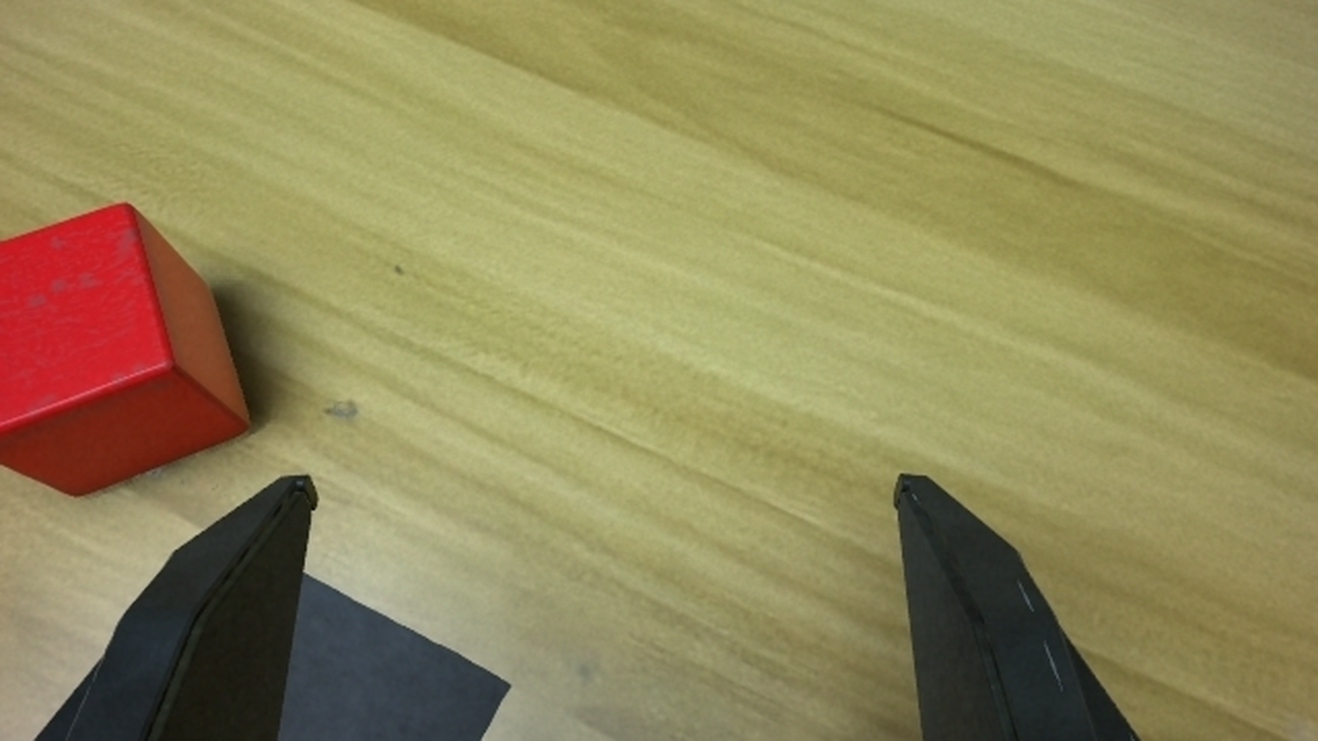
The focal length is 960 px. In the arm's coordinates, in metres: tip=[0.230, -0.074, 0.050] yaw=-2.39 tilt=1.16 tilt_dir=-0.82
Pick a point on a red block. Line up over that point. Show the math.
Red block: at (153, 357)
Where the gripper would land: (621, 587)
Gap right in the picture ≈ -0.088 m
Gap up in the picture ≈ 0.035 m
Picture right, in the arm's axes = (cos(yaw), sin(yaw)) = (cos(-2.39), sin(-2.39)) = (-0.731, -0.683)
Picture up, in the arm's axes = (-sin(yaw), cos(yaw)) = (0.683, -0.731)
Move = gap right × picture right + gap up × picture up = -0.088 × (-0.731, -0.683) + 0.035 × (0.683, -0.731) = (0.088, 0.035) m
New position = tip + move = (0.230, -0.074) + (0.088, 0.035) = (0.318, -0.039) m
Length of the move = √(0.088² + 0.035²) = 0.095 m
Lined up to begin with (within 0.02 m)? 0.095 ≥ 0.02, so no
